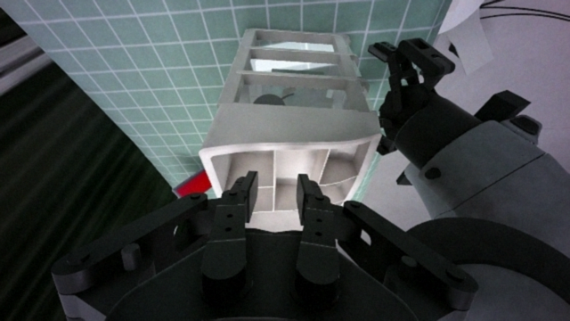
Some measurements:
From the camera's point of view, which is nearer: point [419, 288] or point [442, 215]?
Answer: Point [419, 288].
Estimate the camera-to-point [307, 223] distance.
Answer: 82 millimeters.
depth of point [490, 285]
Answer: 97 millimeters.
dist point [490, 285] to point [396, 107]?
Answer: 203 millimeters.
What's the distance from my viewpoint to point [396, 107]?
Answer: 253 millimeters.
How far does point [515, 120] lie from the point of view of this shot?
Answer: 212 millimeters.
